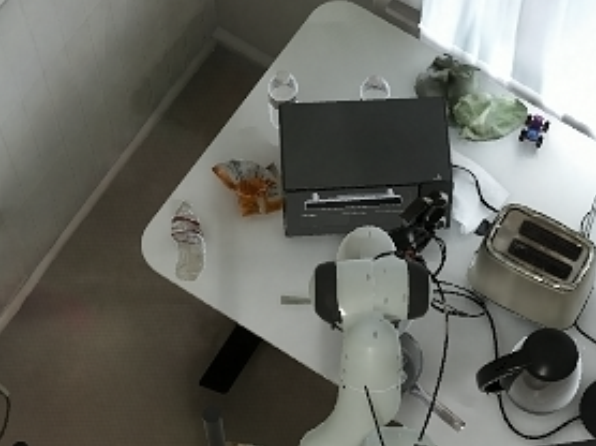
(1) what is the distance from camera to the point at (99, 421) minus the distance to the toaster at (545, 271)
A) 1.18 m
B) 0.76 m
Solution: B)
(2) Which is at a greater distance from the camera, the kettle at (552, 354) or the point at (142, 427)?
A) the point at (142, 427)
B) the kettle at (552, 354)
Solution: A)
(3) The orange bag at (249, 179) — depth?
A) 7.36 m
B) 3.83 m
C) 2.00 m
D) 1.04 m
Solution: B)
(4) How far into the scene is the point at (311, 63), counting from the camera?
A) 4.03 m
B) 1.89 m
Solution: A)
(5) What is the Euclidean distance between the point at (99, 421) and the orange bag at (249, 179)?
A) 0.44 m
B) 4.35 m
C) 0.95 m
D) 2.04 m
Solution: C)
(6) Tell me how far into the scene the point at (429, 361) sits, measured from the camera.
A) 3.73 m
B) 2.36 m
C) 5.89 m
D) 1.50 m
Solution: A)
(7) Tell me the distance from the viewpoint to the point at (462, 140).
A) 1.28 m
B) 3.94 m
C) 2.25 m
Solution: B)
